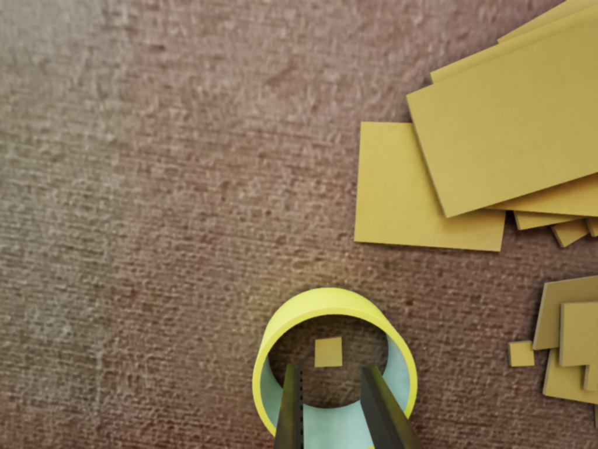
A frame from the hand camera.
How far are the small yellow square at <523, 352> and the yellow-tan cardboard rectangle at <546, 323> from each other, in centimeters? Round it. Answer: ~2 centimeters
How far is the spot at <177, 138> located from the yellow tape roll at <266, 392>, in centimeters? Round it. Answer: ~15 centimeters
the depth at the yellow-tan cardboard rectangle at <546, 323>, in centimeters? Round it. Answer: ~11 centimeters
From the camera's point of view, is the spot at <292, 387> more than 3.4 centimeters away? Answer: yes
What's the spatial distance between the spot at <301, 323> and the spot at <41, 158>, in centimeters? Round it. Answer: ~19 centimeters
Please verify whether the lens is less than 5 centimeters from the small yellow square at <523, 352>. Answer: no
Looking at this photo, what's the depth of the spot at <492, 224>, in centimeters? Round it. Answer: ~11 centimeters
